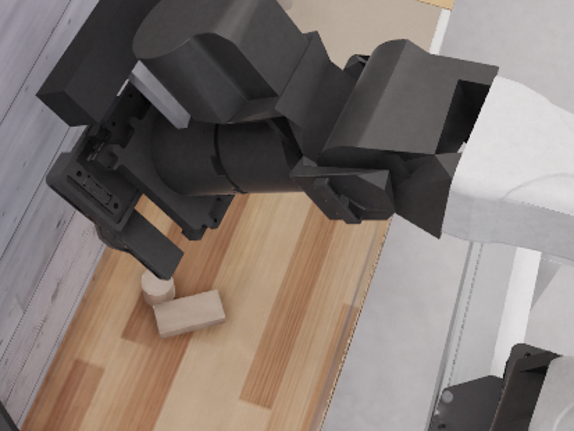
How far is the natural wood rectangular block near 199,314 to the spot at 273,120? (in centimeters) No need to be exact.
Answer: 42 cm
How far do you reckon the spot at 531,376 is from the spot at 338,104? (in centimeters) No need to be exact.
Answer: 30 cm
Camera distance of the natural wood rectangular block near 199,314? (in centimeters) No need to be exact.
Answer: 86 cm
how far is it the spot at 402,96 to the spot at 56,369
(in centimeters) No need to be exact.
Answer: 52 cm
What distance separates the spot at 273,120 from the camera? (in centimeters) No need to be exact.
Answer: 47 cm
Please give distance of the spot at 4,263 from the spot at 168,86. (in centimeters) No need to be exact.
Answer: 27 cm
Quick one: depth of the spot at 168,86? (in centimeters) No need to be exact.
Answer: 47 cm
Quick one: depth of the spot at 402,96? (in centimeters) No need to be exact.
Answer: 44 cm
